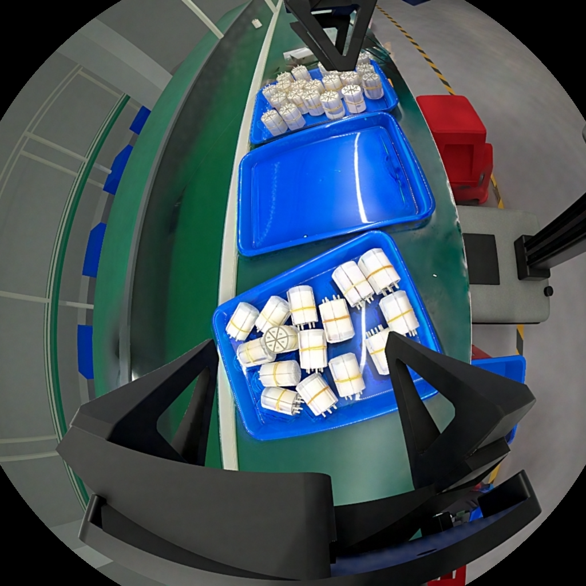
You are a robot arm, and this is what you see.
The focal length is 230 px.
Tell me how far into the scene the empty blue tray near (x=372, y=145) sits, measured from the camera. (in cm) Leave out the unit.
35.8
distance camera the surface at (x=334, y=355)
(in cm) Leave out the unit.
33.9
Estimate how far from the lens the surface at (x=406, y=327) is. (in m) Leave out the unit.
0.269
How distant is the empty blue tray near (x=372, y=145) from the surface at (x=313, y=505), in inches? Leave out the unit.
18.7
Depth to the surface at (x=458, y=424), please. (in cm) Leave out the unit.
5.2
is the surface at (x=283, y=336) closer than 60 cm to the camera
Yes
